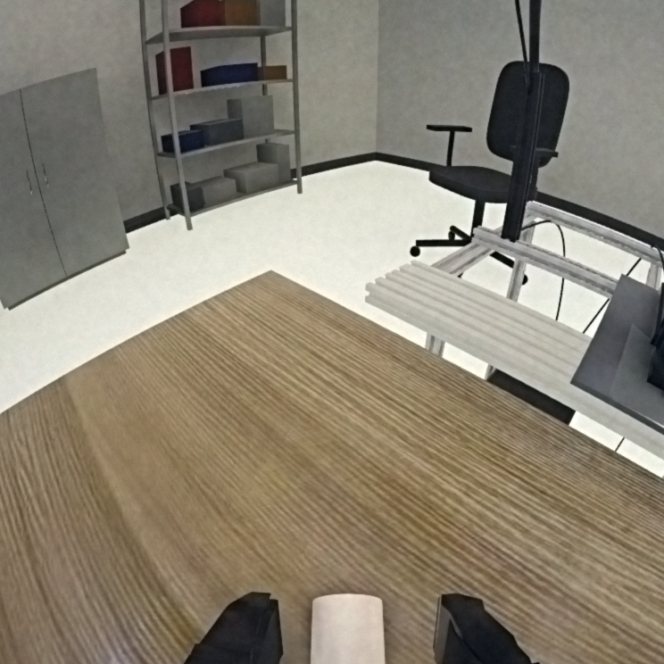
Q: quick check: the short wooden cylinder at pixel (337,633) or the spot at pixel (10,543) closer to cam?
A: The short wooden cylinder at pixel (337,633)
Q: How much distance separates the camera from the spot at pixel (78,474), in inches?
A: Approx. 7.9 inches
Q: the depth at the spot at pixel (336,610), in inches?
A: Approx. 4.8 inches
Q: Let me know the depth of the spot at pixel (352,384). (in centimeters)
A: Approx. 26.5 centimeters
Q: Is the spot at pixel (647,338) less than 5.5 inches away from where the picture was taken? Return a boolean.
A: False
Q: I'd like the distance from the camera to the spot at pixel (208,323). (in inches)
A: Approx. 12.9 inches
